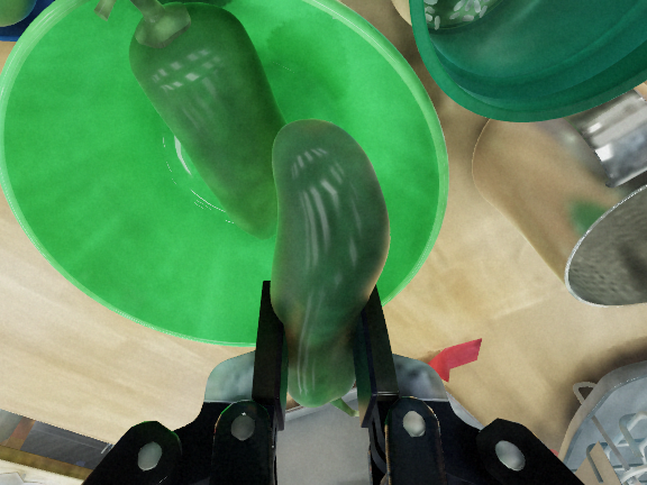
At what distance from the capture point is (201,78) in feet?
0.290

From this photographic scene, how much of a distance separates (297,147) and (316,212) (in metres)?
0.013

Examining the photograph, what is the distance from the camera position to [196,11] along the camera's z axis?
8.9cm

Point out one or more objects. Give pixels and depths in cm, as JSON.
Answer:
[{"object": "small green chili pepper", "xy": [307, 276], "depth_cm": 7.7}]

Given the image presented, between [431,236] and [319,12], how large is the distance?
0.085 m

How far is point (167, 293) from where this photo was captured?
0.169m

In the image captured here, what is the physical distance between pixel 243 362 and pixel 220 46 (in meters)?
0.084

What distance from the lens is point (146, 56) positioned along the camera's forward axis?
0.282 ft

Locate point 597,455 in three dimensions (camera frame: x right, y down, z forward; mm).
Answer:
(262, 206, 349)

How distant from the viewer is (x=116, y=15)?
8.9cm

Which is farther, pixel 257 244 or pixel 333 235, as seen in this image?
pixel 257 244

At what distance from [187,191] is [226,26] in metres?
0.113

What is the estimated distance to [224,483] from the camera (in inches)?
2.48

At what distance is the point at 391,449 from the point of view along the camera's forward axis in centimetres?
7.1

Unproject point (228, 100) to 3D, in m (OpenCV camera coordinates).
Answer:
(-0.028, -0.041, 0.096)

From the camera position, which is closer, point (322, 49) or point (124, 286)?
point (322, 49)

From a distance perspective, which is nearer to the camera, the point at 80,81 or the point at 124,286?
the point at 80,81

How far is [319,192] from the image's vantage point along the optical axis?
6.3 centimetres
